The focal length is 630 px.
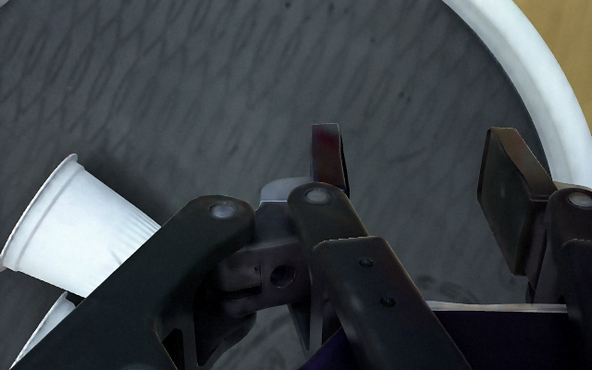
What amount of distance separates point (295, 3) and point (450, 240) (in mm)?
114

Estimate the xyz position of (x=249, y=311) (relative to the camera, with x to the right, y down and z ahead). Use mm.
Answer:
(-9, 25, 126)

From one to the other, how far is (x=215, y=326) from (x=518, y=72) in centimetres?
17.4

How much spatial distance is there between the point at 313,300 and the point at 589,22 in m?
0.390

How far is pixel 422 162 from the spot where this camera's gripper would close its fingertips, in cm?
8.5

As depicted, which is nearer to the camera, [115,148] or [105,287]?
[105,287]

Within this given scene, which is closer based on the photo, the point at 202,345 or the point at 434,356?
the point at 434,356

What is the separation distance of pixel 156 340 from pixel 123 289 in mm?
13

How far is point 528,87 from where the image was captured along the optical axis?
244 mm

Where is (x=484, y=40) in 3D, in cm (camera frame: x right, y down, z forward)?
(7.4, -5.7, 25.0)

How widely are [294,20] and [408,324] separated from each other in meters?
0.191

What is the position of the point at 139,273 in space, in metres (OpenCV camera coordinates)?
(-0.025, 0.014, 0.101)

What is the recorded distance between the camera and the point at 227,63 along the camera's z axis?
0.846ft

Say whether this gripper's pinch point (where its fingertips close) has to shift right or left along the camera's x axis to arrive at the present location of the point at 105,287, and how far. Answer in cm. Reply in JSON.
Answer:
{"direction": "left", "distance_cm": 6.0}

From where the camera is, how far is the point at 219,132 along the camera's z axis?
25.9cm

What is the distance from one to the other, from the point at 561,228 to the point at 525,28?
0.477 ft

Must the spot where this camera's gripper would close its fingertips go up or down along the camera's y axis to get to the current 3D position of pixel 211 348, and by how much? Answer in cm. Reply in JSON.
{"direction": "down", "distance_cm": 3.9}

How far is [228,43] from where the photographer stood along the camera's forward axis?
0.845ft

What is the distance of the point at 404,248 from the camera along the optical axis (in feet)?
0.834

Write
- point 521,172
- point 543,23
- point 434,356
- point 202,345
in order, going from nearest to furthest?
point 434,356 → point 202,345 → point 521,172 → point 543,23

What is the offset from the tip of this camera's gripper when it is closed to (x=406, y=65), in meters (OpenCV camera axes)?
(0.014, -0.040, 0.082)

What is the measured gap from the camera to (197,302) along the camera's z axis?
13.0 centimetres

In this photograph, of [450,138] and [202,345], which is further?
[450,138]

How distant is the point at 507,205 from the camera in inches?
5.90

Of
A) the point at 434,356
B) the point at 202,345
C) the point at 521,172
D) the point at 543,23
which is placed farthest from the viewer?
the point at 543,23

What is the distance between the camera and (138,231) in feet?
0.755

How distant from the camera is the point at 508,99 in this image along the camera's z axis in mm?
250
